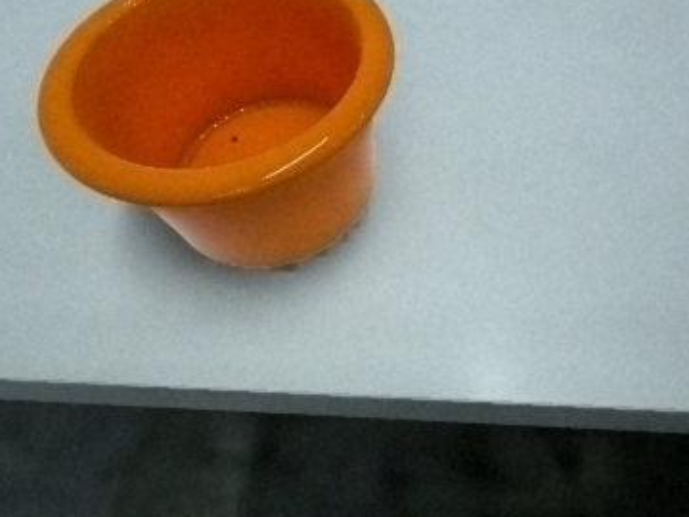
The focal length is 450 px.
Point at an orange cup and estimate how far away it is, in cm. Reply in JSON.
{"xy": [180, 69], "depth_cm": 8.5}
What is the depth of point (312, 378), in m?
0.074
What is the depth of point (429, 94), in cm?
10.7
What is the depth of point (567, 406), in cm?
7.1
